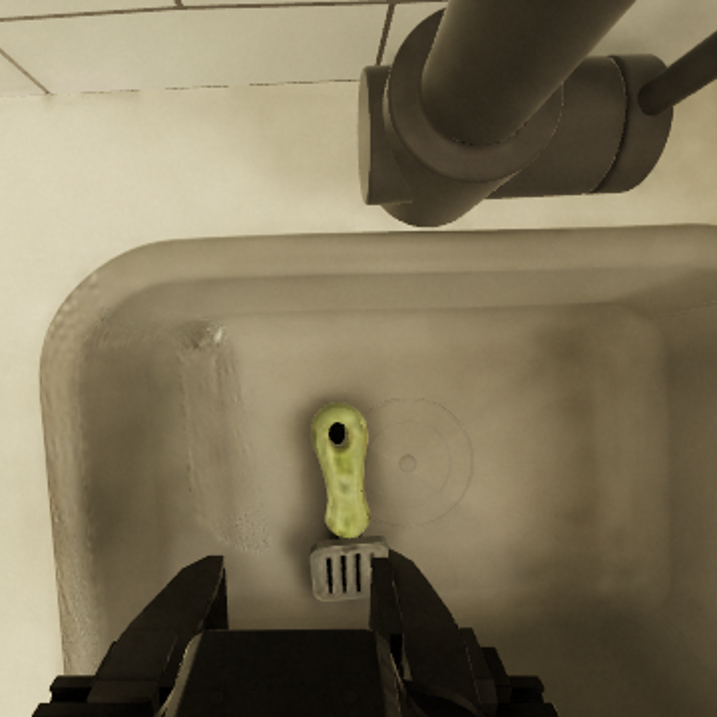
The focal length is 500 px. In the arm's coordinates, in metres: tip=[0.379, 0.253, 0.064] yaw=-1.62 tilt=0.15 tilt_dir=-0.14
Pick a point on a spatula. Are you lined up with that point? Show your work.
Spatula: pixel (355, 522)
Going straight down, the gripper lands at: (308, 485)
Offset right in the image ≈ 0.020 m
Offset up in the image ≈ -0.010 m
Image right, in the arm's axes = (cos(yaw), sin(yaw)) = (cos(-1.62), sin(-1.62)) = (-0.049, -0.999)
Image up, in the arm's axes = (-sin(yaw), cos(yaw)) = (0.999, -0.049)
Move = offset right × image right + offset up × image up = 0.020 × (-0.049, -0.999) + (-0.010) × (0.999, -0.049) = (-0.011, -0.019) m
Goal = tip + move = (0.379, 0.253) + (-0.011, -0.019) = (0.368, 0.234) m
Length of the move = √((-0.011)² + (-0.019)²) = 0.022 m
Lined up (within 0.02 m)? 0.022 ≥ 0.02, so no
